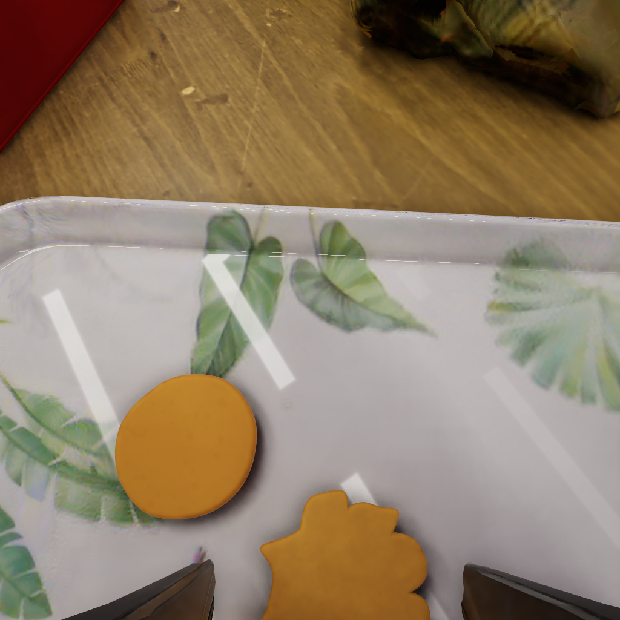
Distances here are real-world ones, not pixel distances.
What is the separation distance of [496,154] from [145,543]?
0.200 meters

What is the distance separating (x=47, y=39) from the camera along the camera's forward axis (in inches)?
7.49

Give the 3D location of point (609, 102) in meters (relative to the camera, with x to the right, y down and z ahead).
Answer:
(0.128, -0.089, 0.179)

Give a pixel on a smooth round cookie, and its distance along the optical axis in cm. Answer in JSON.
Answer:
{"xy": [181, 442], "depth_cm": 12.8}

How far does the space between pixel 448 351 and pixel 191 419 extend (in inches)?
3.52

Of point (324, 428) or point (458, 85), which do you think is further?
point (458, 85)

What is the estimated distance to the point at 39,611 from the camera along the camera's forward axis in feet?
0.400

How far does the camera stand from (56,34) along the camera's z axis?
19.3 cm

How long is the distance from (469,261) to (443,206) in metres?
0.031

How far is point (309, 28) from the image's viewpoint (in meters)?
0.213

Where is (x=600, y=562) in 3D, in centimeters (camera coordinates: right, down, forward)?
(8.6, 7.5, 12.3)

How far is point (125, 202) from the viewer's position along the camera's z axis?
153 mm

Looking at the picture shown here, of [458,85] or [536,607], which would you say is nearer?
[536,607]

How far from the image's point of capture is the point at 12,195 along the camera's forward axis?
0.181 metres

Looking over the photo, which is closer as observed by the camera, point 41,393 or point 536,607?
point 536,607

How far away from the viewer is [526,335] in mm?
148

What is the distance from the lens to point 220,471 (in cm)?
12.5
